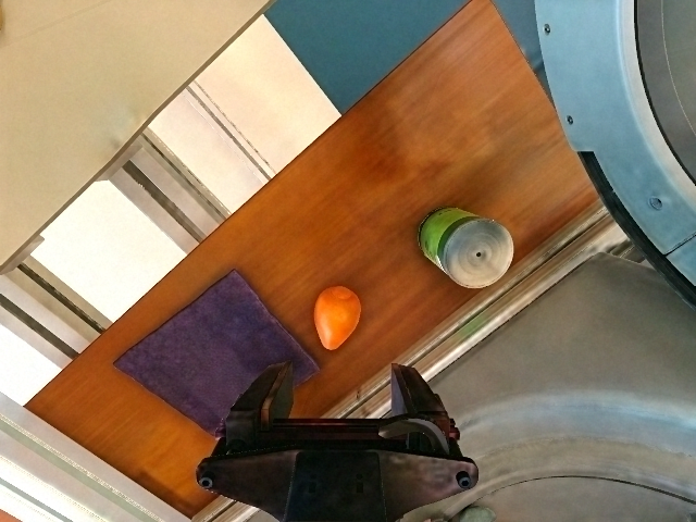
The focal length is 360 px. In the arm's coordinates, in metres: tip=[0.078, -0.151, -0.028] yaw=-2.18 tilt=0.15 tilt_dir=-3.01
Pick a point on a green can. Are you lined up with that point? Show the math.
Green can: at (469, 244)
Going straight down, the gripper lands at: (333, 330)
Gap right in the picture ≈ 0.080 m
Gap up in the picture ≈ 0.065 m
Picture right, in the arm's axes = (cos(yaw), sin(yaw)) = (cos(-2.18), sin(-2.18)) = (-0.572, -0.820)
Picture up, in the arm's axes = (-sin(yaw), cos(yaw)) = (0.820, -0.572)
Move = gap right × picture right + gap up × picture up = 0.080 × (-0.572, -0.820) + 0.065 × (0.820, -0.572) = (0.008, -0.103) m
Target = tip + move = (0.078, -0.151) + (0.008, -0.103) = (0.086, -0.254) m
Length of the move = √(0.008² + (-0.103)²) = 0.103 m
Lined up (within 0.02 m)? 0.103 ≥ 0.02, so no
